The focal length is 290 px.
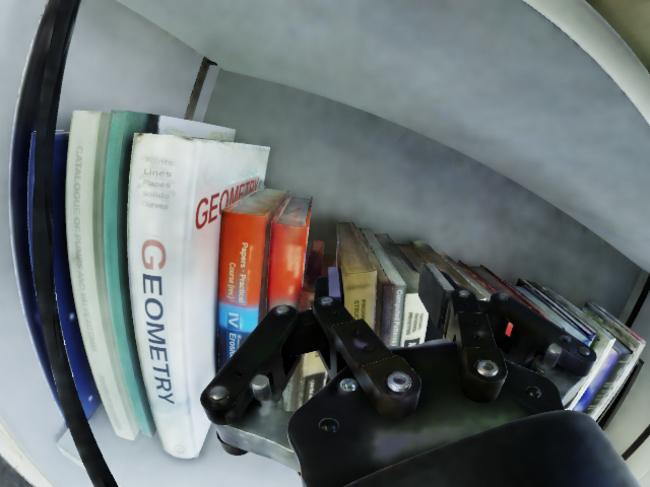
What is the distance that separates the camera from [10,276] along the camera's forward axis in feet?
0.36

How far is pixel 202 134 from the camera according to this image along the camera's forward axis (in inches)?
9.08

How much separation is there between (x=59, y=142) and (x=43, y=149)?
128 mm

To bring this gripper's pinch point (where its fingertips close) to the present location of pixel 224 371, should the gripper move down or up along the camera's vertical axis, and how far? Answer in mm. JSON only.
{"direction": "down", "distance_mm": 18}

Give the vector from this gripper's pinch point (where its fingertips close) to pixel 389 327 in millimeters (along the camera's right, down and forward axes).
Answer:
(20, 47, 56)

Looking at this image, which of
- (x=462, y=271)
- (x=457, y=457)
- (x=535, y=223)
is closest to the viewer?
(x=457, y=457)

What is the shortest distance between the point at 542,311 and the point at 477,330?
0.30 m

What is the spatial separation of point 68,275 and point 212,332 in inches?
5.25

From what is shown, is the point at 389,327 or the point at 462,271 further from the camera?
the point at 462,271

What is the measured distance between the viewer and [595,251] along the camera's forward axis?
0.38 metres

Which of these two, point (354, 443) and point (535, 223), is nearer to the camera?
point (354, 443)

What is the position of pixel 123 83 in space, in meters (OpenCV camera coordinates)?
(-0.165, -0.131, 0.169)

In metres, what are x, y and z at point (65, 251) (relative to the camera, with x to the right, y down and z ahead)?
(-0.183, 0.005, 0.145)

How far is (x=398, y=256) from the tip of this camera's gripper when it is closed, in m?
0.13

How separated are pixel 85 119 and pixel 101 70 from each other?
7.3 centimetres

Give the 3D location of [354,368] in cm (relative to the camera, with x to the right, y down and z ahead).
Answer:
(0.9, 3.6, 7.8)

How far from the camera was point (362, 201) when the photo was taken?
373 mm

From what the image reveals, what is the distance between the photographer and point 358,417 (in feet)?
0.21

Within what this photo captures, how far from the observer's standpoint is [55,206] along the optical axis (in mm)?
125

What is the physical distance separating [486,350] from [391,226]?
1.043 ft

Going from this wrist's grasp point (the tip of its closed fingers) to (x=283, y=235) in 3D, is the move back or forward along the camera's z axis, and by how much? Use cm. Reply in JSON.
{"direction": "forward", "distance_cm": 3.9}

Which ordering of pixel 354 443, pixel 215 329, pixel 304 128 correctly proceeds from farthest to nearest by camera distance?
pixel 304 128 > pixel 215 329 > pixel 354 443

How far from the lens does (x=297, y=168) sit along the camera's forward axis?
0.36m

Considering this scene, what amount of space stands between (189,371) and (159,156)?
0.15 m

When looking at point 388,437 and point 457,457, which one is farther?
point 388,437

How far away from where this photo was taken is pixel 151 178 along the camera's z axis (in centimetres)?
12.6

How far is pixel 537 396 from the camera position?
5.9 cm
